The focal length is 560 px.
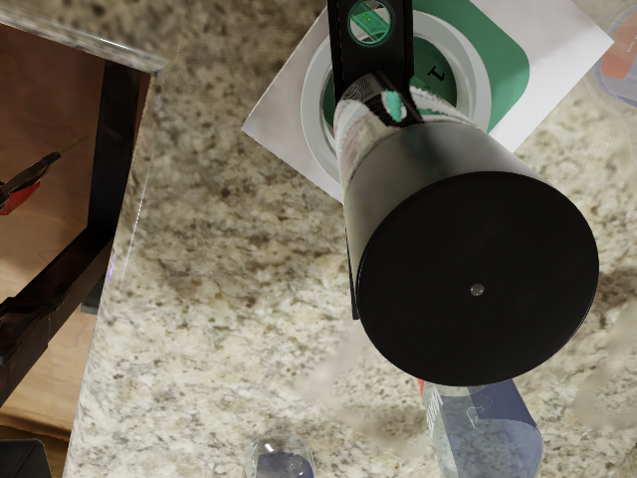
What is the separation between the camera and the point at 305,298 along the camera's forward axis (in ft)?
1.461

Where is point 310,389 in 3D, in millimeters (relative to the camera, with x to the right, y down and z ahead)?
(-7, 128, 480)

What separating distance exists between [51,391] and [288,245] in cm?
137.4

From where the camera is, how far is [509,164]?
4.56 inches

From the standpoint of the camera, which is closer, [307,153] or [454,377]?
[454,377]

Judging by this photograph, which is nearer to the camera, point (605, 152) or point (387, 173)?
point (387, 173)

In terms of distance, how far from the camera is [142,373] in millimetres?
474

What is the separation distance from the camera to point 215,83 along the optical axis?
0.381 m

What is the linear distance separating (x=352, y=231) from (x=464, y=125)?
0.045 meters

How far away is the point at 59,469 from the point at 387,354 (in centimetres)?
182.1

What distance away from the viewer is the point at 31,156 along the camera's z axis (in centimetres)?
127.7

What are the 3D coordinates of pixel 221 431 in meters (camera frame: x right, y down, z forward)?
(-0.086, 0.170, 0.498)

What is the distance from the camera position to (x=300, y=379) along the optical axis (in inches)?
18.75

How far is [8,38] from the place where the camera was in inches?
46.36

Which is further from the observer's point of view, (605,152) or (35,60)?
(35,60)

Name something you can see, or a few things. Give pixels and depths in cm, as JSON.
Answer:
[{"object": "spray can", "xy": [365, 122], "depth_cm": 18.5}, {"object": "clear tape roll", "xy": [465, 62], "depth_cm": 28.2}]

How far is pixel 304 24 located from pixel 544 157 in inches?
7.55

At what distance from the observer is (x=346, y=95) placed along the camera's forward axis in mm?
256
